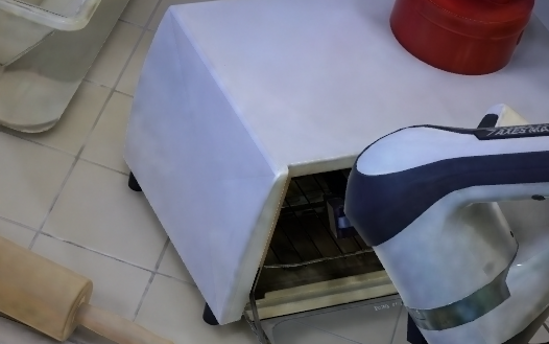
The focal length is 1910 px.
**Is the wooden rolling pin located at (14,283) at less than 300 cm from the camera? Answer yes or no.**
Yes.

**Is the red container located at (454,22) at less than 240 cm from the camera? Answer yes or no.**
Yes.

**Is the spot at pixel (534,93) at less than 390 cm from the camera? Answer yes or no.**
Yes.

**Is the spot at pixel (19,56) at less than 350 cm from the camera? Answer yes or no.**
Yes.

